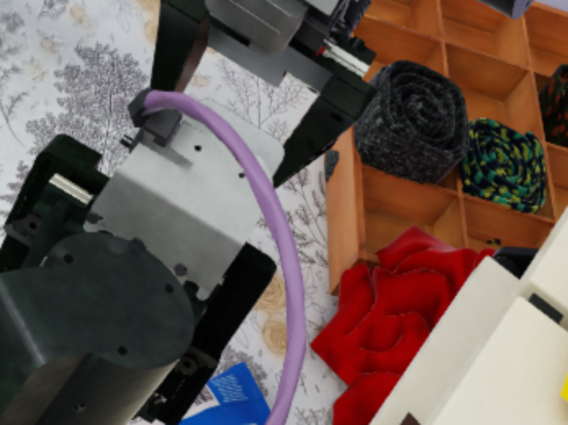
Query: If I'm looking through this camera, how far away is the green rolled tie near [521, 172]?
a. 172.8 cm
b. 115.7 cm
Result: b.
Query: Quick one: depth of pixel [87, 36]?
a. 112.9 cm
b. 34.5 cm
c. 204.3 cm
d. 62.4 cm
Result: a.
Query: Is pixel [25, 139] set back farther from the camera than pixel [0, 417]?
a. No
b. Yes
Result: b.
